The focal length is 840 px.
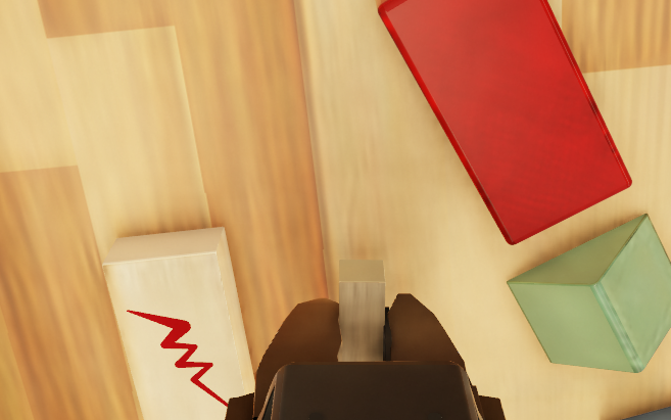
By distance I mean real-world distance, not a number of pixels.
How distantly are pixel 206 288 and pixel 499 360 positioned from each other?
0.278ft

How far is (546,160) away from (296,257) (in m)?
0.073

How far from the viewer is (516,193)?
18.0cm

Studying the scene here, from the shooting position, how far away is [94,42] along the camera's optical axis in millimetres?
198

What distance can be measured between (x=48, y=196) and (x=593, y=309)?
13.9 cm

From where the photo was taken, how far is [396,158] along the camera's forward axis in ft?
0.686

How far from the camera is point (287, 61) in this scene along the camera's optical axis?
0.199 m

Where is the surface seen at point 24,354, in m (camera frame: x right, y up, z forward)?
(-0.086, -0.040, 0.233)

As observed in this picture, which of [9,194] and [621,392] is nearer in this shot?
[9,194]

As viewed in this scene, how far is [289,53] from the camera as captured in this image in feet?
0.652

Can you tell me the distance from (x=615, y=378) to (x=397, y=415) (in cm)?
14.2

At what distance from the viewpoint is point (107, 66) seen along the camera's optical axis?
0.200 m

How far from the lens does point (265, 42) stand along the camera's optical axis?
0.648 ft

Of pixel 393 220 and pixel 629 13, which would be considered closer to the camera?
pixel 629 13

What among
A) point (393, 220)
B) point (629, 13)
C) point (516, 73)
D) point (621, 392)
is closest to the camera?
point (516, 73)

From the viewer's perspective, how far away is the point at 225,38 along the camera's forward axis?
197 mm

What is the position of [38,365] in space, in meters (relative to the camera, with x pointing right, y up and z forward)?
(-0.083, -0.043, 0.234)
